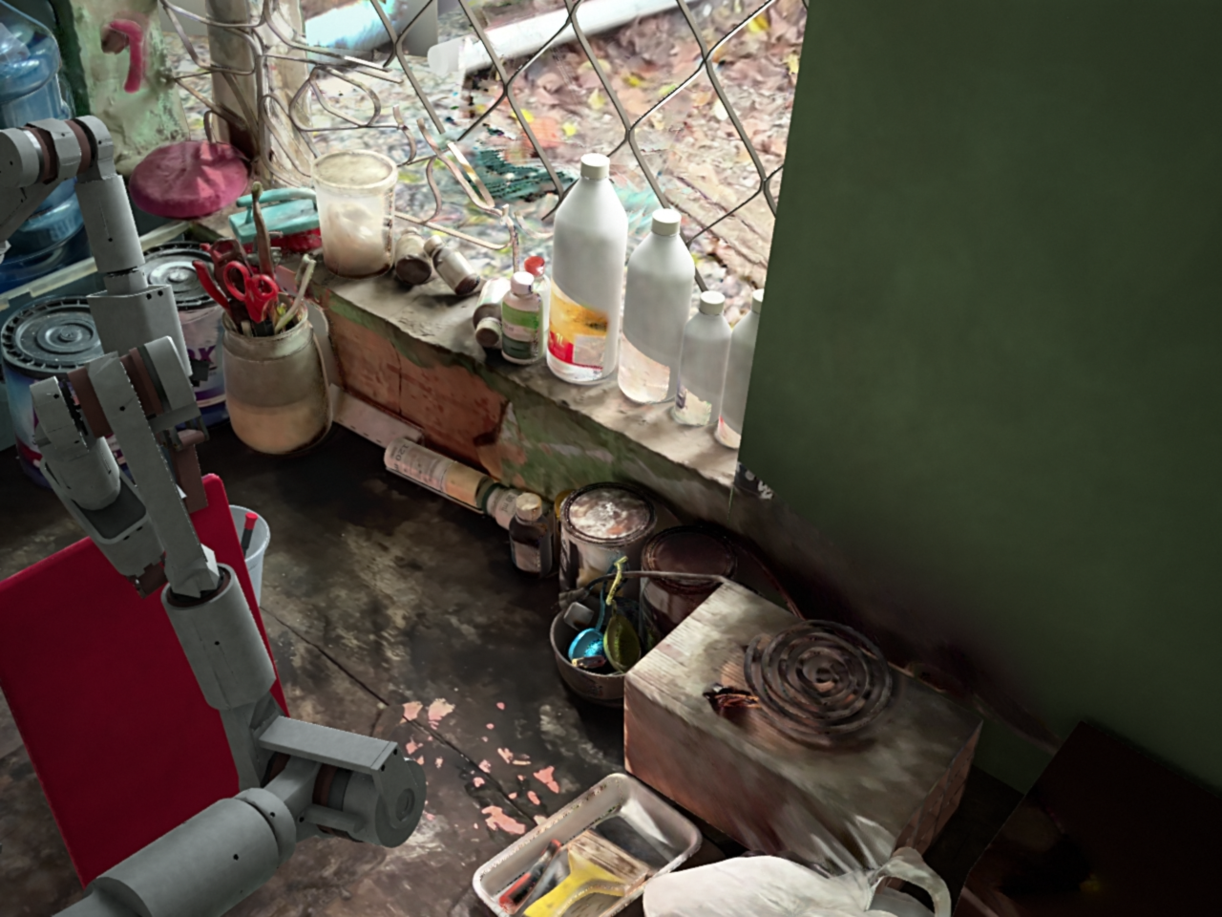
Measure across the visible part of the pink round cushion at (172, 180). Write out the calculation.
Actual size ≈ 16.4 cm
Edges: (129, 180), (249, 180)
Size in the image = 249 − 129 = 120 px
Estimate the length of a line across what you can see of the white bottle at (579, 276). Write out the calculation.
Actual size ≈ 8.4 cm
Edges: (552, 275), (623, 279)
Size in the image = √((623 − 552)² + (279 − 275)²) = 71 px
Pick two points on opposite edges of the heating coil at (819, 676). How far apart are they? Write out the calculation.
Actual size ≈ 14.9 cm
Edges: (745, 655), (889, 697)
Size in the image = √((889 − 745)² + (697 − 655)²) = 150 px
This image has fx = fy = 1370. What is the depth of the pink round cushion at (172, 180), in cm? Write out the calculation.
Distance from the camera = focal length × actual size ÷ size in the image = 1370 × 16.4 ÷ 120 = 187.2 cm
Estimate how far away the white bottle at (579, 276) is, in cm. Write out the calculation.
Distance from the camera = focal length × actual size ÷ size in the image = 1370 × 8.4 ÷ 71 = 162.1 cm
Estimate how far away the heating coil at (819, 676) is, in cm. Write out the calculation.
Distance from the camera = focal length × actual size ÷ size in the image = 1370 × 14.9 ÷ 150 = 136.1 cm
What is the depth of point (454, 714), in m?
1.519
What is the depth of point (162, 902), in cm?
86.0
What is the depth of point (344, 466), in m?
1.841
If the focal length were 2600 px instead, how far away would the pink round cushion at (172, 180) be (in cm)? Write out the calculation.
Distance from the camera = focal length × actual size ÷ size in the image = 2600 × 16.4 ÷ 120 = 355.3 cm
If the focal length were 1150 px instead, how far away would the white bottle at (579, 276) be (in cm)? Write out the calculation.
Distance from the camera = focal length × actual size ÷ size in the image = 1150 × 8.4 ÷ 71 = 136.1 cm
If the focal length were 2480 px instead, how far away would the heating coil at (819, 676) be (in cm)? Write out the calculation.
Distance from the camera = focal length × actual size ÷ size in the image = 2480 × 14.9 ÷ 150 = 246.3 cm
